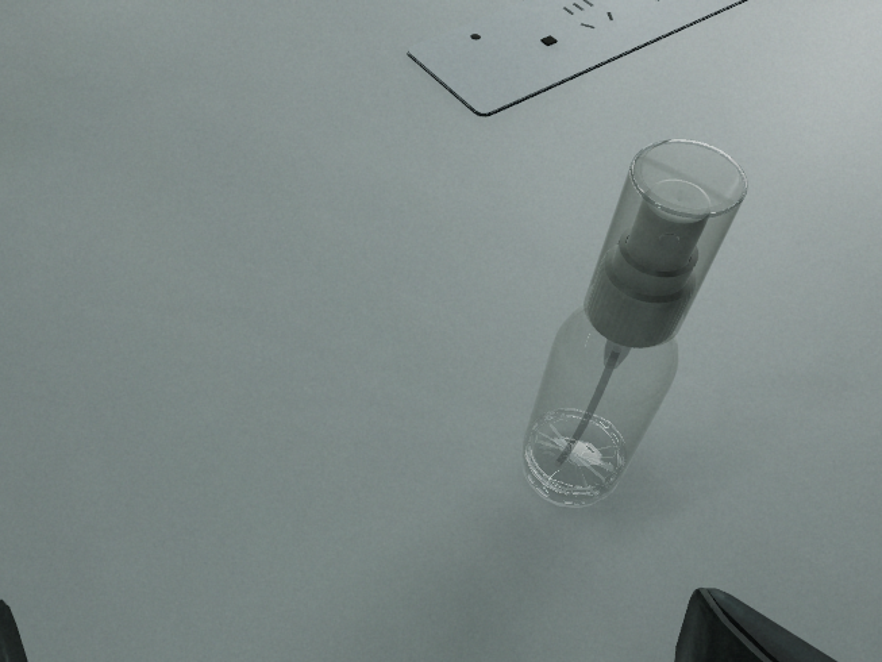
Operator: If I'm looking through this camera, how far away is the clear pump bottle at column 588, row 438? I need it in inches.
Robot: 8.6 in
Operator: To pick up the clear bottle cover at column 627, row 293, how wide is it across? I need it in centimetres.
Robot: 2.3 cm
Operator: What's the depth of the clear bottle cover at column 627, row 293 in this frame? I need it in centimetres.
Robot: 17.9 cm
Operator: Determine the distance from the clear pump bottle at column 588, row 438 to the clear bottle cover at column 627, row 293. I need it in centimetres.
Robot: 5.1 cm
